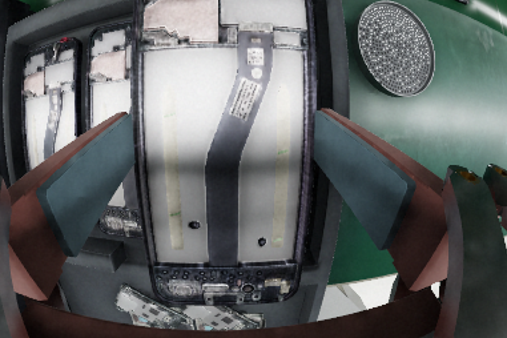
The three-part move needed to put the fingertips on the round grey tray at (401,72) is 0.21 m to the right, 0.03 m up and 0.13 m forward.
